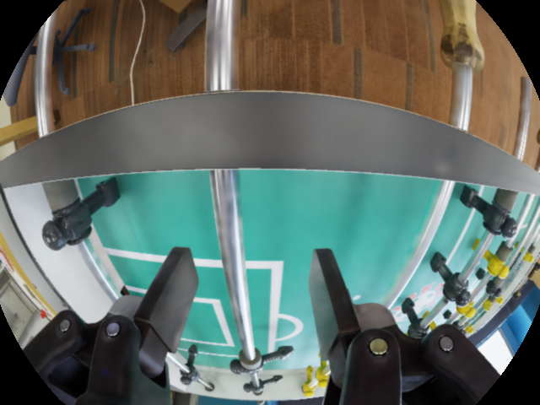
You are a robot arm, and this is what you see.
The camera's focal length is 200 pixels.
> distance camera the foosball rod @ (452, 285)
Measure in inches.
Around 7.0 inches
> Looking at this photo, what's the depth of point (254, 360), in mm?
Around 214 millimeters
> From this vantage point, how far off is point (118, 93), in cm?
Around 71.7 centimeters
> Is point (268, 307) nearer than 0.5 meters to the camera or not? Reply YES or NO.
YES
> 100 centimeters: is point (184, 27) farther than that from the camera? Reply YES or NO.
NO
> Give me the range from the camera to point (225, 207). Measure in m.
Around 0.100 meters
